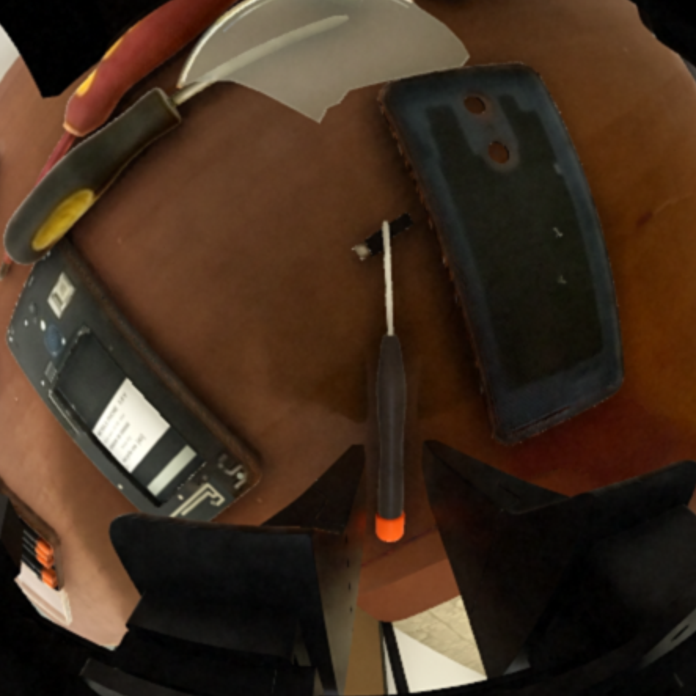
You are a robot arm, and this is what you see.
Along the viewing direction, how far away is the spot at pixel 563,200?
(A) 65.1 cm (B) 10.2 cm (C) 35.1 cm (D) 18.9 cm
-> (B)
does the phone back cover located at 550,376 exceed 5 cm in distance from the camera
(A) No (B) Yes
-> (B)
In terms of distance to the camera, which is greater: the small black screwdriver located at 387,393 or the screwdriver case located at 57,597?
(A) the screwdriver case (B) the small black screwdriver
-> (A)
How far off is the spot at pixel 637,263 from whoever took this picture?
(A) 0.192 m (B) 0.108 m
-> (B)
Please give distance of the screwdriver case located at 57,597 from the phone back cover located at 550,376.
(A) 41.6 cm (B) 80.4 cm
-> (A)
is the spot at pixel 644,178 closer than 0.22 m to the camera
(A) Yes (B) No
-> (A)
